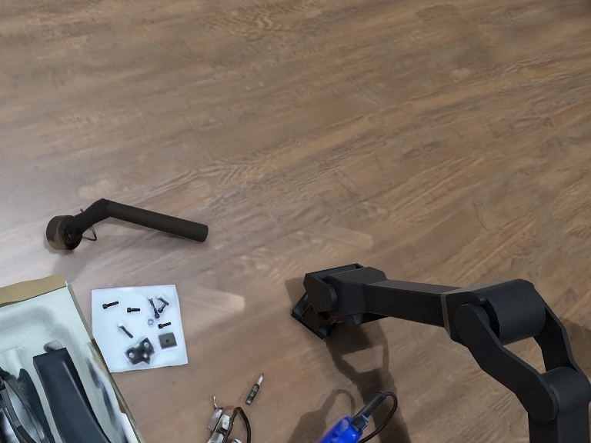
Along the viewing direction, how far away is the dark bent tube located at (60, 232)? Reply in plain English.
Answer:
It's roughly 77.2 centimeters from the lens.
Find the distance between the dark bent tube located at (60, 232) and the white sheet located at (106, 321). Reply in plain English.
Answer:
Close to 13.0 centimeters.
Is the white sheet located at (106, 321) nearer to the camera than the black curved strips located at (3, 393), or the other way round? Reply in plain English.
Answer:
Going with the black curved strips.
Taking the point at (93, 237) as the reference, how far behind it is the point at (274, 201) in depth? Reply in plain English.
Answer:
That's about 13.6 centimeters.
